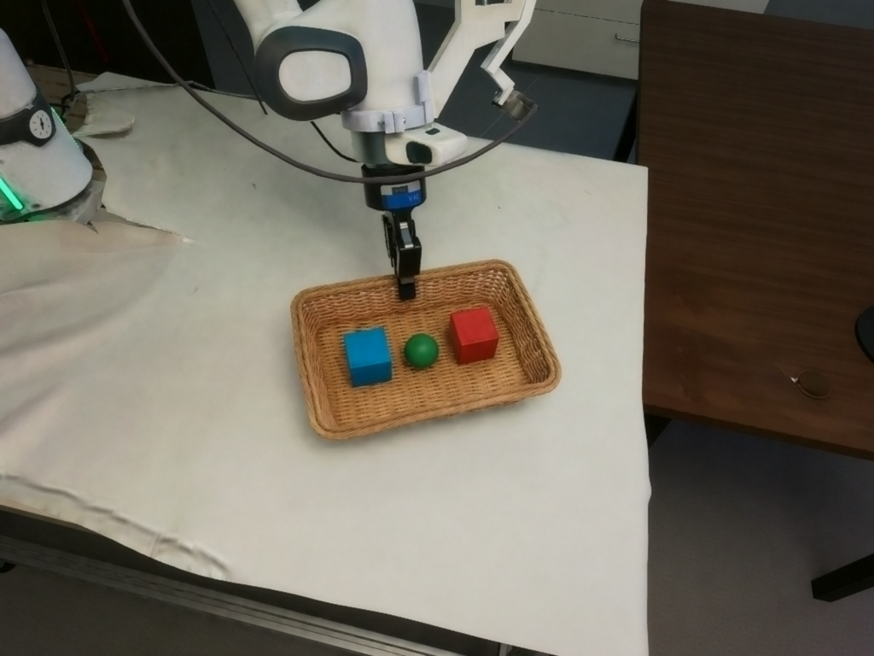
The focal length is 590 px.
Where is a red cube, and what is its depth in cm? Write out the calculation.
Position in the image: (473, 338)
Endpoints: (468, 310), (478, 361)
Size in the image = √((478 - 468)² + (361 - 310)²) = 52 px
Actual size ≈ 6.8 cm
Distance from the camera = focal length × actual size / size in the image = 590 × 6.8 / 52 = 77.2 cm
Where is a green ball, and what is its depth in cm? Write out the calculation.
Position in the image: (415, 349)
Endpoints: (408, 338), (433, 363)
Size in the image = √((433 - 408)² + (363 - 338)²) = 35 px
Actual size ≈ 4.4 cm
Distance from the camera = focal length × actual size / size in the image = 590 × 4.4 / 35 = 74.2 cm
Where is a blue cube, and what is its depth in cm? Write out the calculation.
Position in the image: (373, 354)
Endpoints: (363, 330), (373, 383)
Size in the image = √((373 - 363)² + (383 - 330)²) = 54 px
Actual size ≈ 6.8 cm
Distance from the camera = focal length × actual size / size in the image = 590 × 6.8 / 54 = 74.3 cm
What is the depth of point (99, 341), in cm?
78.4
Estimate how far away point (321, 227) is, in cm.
92.9
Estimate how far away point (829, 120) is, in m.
1.213
